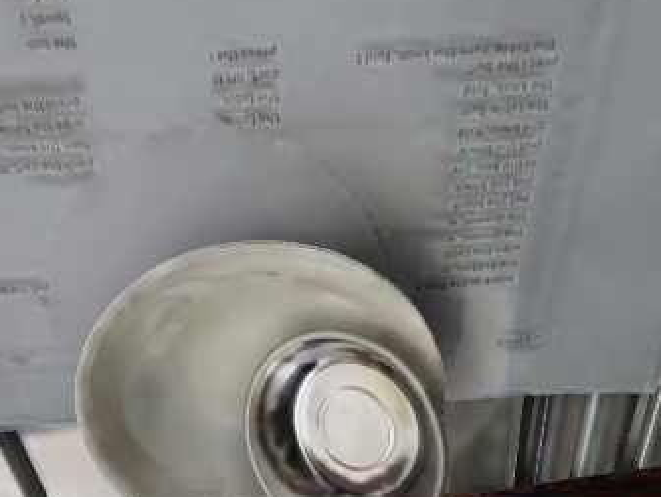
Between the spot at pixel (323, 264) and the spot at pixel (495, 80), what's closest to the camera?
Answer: the spot at pixel (323, 264)
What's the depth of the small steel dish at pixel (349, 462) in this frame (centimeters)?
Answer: about 12.1 cm
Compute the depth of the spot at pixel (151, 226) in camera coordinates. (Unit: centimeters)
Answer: about 12.2 cm
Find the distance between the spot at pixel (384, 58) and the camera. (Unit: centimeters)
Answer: about 12.3 cm
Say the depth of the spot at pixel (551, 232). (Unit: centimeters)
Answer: about 14.0 cm
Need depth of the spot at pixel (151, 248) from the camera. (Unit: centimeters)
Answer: about 12.4 cm
